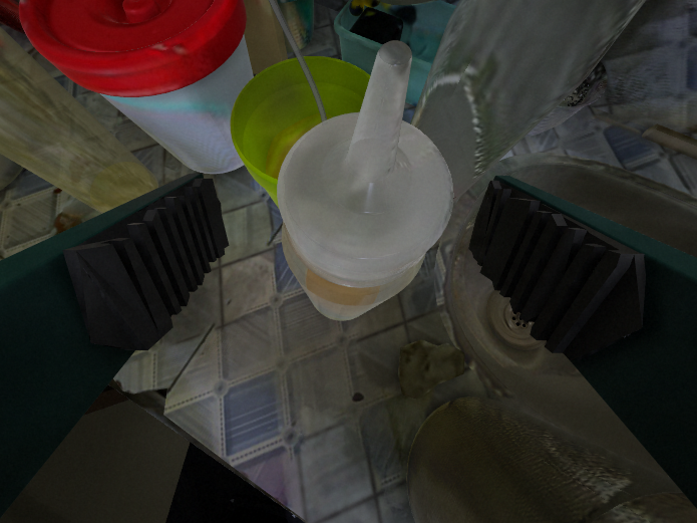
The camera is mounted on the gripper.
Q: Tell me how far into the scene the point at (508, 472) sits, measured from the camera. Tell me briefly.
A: It's 0.152 meters away.
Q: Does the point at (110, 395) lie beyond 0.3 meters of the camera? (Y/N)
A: Y
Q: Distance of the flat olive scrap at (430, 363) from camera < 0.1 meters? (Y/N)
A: N
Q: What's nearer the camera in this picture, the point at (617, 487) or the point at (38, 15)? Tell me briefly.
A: The point at (617, 487) is nearer.
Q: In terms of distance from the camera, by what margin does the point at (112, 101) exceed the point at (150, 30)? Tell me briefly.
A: Around 0.027 meters, I think.
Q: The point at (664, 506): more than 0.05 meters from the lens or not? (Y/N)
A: Y
